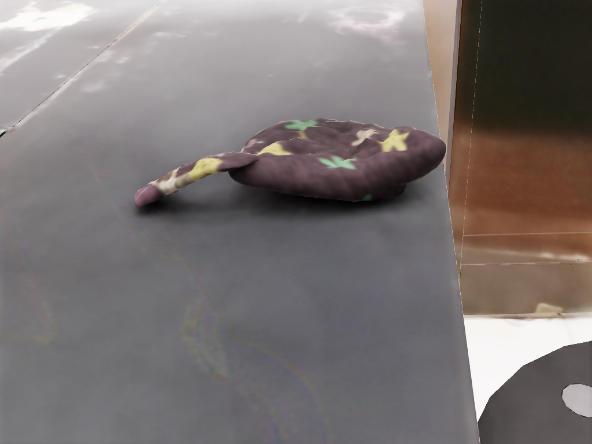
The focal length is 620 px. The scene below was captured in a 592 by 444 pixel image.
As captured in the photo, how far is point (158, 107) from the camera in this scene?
0.271 m

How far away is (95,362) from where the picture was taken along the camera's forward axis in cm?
14.6

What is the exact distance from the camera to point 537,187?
70.1 cm

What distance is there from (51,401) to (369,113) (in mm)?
172

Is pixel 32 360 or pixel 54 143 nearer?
pixel 32 360

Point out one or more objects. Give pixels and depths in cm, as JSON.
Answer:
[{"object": "purple patterned cloth", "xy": [285, 166], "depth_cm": 18.7}]

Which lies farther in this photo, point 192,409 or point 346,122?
point 346,122

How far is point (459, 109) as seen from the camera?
0.664 m

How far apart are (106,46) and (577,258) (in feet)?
1.966

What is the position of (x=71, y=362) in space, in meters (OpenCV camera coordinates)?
(-0.053, 0.033, 0.146)

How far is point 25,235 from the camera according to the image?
19.1cm

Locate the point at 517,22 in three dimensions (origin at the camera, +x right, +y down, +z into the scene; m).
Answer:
(0.229, -0.206, 0.638)

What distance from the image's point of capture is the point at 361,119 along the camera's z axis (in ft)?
0.833

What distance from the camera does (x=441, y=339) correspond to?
14.9 cm

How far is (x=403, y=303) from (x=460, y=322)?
1.5 cm

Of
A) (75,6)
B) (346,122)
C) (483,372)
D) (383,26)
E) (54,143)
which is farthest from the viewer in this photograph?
(483,372)

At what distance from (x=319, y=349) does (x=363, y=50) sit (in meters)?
0.219

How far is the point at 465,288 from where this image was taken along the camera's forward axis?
74.1 cm
